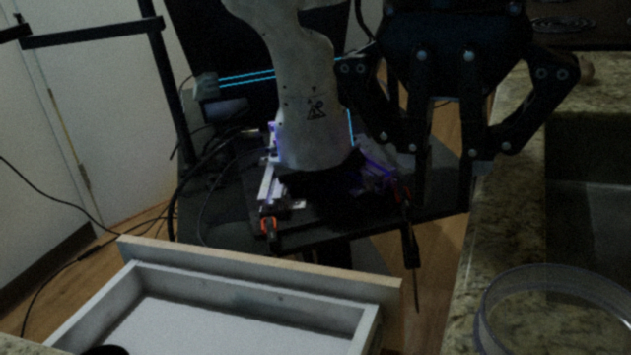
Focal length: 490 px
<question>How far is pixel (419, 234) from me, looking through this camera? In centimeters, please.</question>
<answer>203.2 centimeters</answer>
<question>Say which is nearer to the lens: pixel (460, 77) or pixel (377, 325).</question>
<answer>pixel (460, 77)</answer>
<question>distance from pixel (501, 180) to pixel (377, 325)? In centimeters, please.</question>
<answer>28.7 centimeters</answer>
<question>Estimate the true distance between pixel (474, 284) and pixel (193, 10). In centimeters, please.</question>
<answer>86.7 centimeters</answer>
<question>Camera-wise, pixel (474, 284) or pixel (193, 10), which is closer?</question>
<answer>pixel (474, 284)</answer>
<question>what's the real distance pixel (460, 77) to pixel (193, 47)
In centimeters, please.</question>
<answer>107.1 centimeters</answer>
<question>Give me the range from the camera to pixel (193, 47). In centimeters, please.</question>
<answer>122.8 centimeters</answer>
